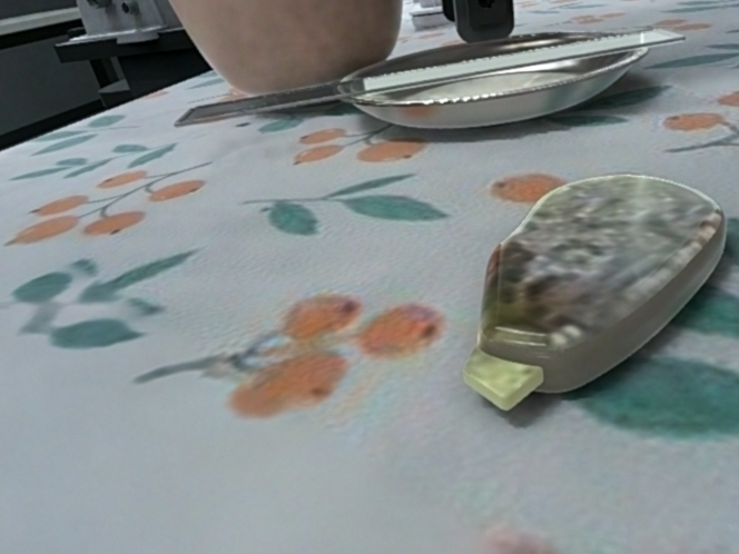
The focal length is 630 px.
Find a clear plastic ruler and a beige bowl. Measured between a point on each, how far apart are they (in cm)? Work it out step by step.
Clear plastic ruler: pixel (289, 101), depth: about 25.8 cm
Beige bowl: pixel (277, 47), depth: about 29.0 cm
Offset in the image plane: about 4.1 cm
Depth offset = 29.0 - 25.8 = 3.2 cm
Straight-line distance = sqrt(offset in the image plane^2 + depth offset^2) = sqrt(4.1^2 + 3.2^2) = 5.2 cm
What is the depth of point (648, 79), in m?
0.287
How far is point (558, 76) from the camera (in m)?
0.312
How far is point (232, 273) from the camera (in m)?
0.169
